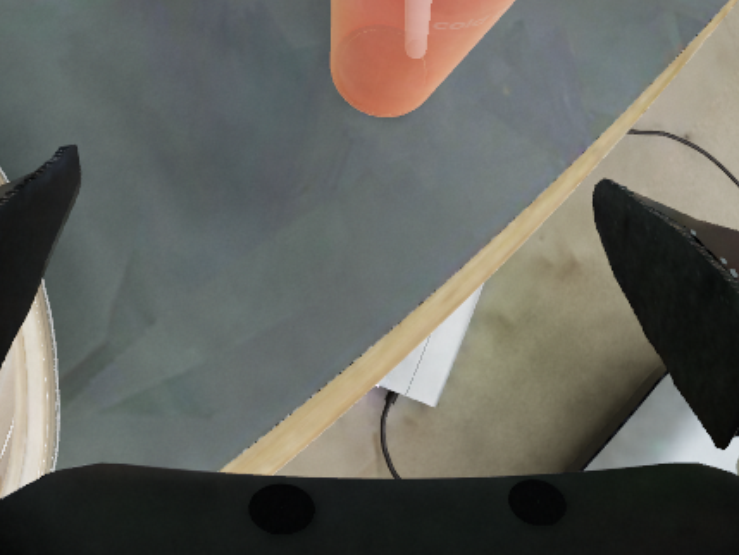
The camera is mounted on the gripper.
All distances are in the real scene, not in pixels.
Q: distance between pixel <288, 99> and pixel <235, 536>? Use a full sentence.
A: A straight line from pixel <288, 99> to pixel <235, 536> would be 30.4 cm long.
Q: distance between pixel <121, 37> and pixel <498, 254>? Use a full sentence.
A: A straight line from pixel <121, 37> to pixel <498, 254> would be 23.1 cm long.
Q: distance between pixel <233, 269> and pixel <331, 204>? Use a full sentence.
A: A straight line from pixel <233, 269> to pixel <331, 204> would be 5.8 cm long.
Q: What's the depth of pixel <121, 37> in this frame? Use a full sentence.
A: The distance between the lens and pixel <121, 37> is 31.5 cm.
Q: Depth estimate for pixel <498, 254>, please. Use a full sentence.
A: Pixel <498, 254> lies at roughly 33.4 cm from the camera.
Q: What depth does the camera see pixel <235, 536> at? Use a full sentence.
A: From where the picture was taken, pixel <235, 536> is about 4.2 cm away.
